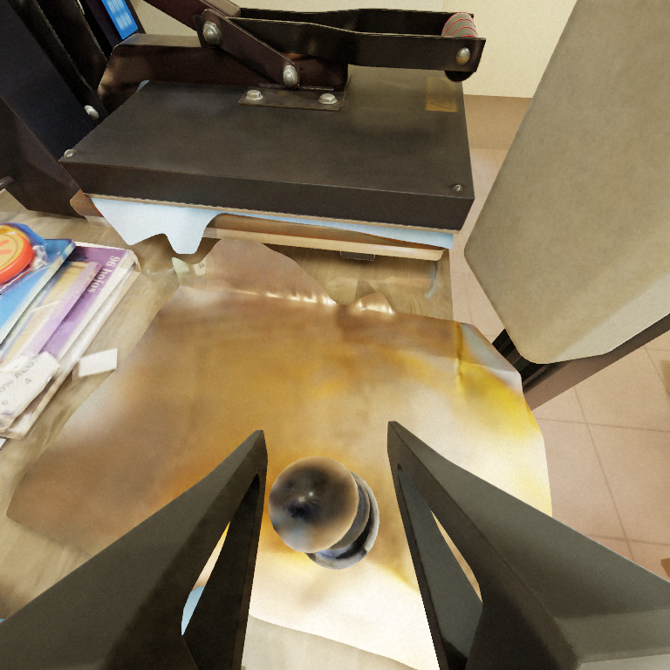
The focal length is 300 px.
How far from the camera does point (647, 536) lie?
814 millimetres

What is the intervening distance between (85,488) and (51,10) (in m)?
0.526

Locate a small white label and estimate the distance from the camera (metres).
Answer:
(82,369), 0.292 metres

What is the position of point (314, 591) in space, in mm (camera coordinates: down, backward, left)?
(170, -197, 14)

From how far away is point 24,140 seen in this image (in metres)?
0.321

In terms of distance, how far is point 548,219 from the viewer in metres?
0.229

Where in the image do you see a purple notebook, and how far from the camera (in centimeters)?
(100, 289), 31.7 centimeters

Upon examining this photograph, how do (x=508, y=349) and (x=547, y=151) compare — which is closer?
(x=547, y=151)

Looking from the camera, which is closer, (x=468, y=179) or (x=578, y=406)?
(x=468, y=179)

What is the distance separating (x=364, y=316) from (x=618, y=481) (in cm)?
109.0

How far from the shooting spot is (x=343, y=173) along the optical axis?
0.840 feet

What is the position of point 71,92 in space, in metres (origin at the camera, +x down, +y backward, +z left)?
(-0.282, -0.347, 0.307)

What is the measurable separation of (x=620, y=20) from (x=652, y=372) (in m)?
1.380

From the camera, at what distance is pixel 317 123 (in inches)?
11.83

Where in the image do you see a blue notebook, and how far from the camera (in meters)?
(12, 303), 0.272 meters

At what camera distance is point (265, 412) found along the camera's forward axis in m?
0.266

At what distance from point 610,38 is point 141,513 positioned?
1.393 ft

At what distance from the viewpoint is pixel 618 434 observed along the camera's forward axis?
95.9 cm

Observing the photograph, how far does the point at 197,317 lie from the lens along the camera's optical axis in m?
0.323

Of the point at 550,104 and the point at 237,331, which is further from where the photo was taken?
the point at 237,331
